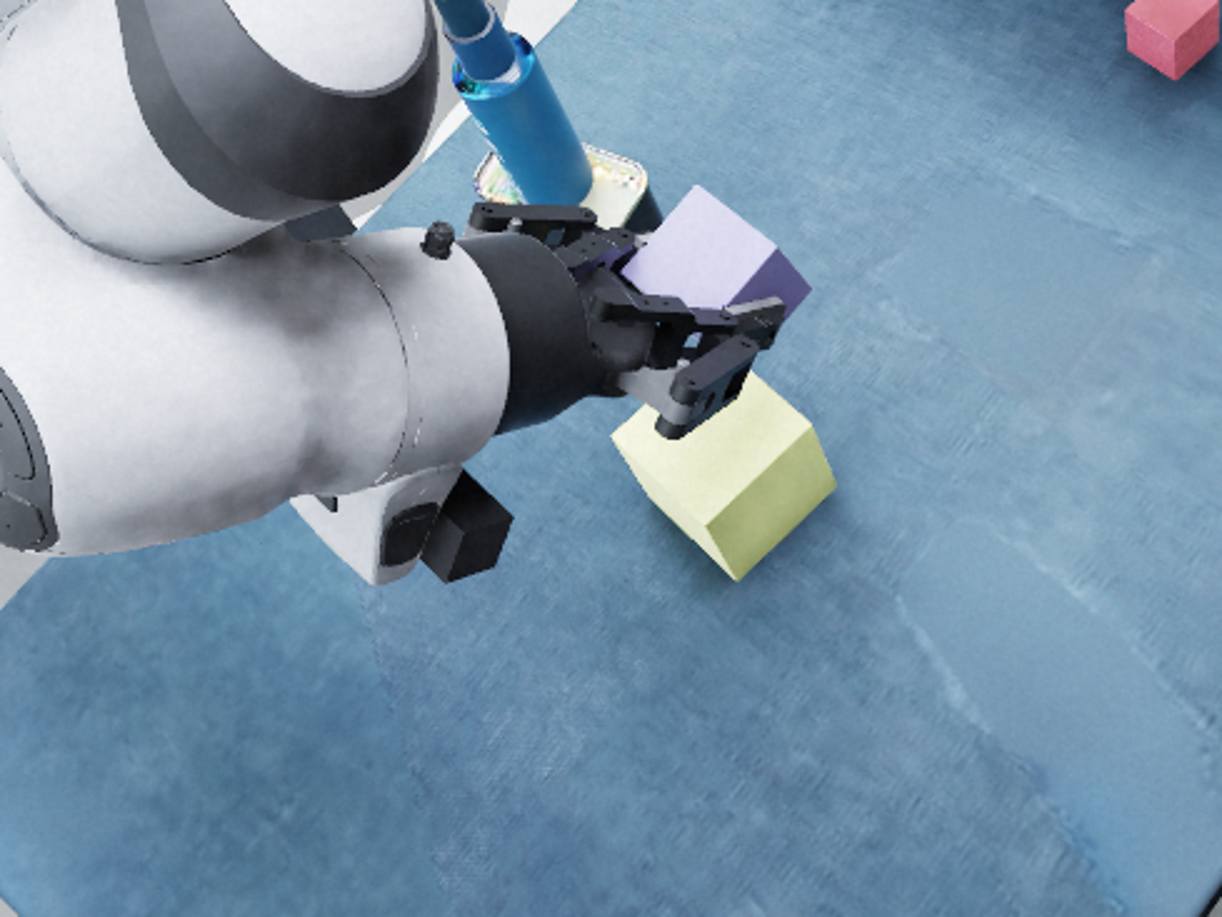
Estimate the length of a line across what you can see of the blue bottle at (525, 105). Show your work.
True size ≈ 3.9 cm
Edge pixels: (480, 128), (554, 91)
Size in the image = √((554 − 480)² + (128 − 91)²) = 83 px
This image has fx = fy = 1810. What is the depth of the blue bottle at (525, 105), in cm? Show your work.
Depth = focal length × true size ÷ size in the image = 1810 × 3.9 ÷ 83 = 85.0 cm
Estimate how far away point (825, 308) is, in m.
0.962
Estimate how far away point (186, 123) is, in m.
0.491
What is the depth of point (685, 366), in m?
0.692
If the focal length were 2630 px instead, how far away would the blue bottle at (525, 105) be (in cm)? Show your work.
Depth = focal length × true size ÷ size in the image = 2630 × 3.9 ÷ 83 = 123.6 cm
